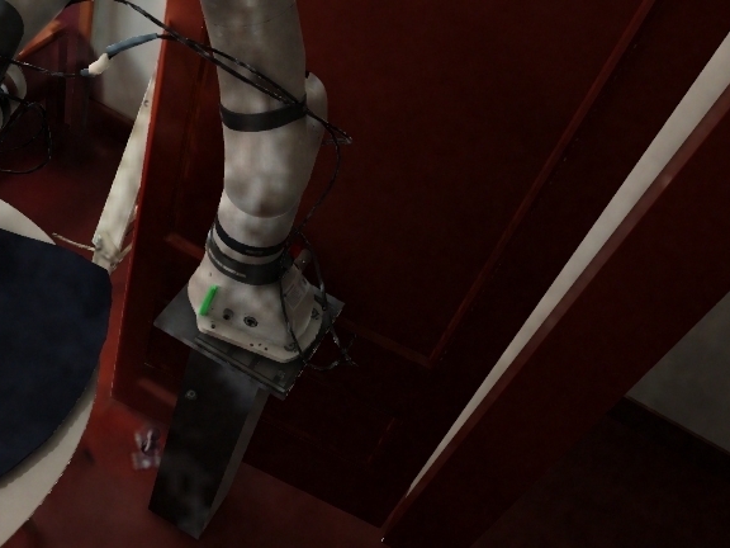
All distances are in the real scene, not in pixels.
range point [176, 331] to point [12, 320]:
0.25 m.
point [12, 320] depth:
1.20 m.
measured distance point [247, 278] to point [74, 307]:
0.29 m.
deeper object, point [221, 41] vs point [183, 416]:
Point [183, 416].
point [24, 434] distance from viewpoint:
1.09 m.
point [74, 307] distance from viewpoint:
1.25 m.
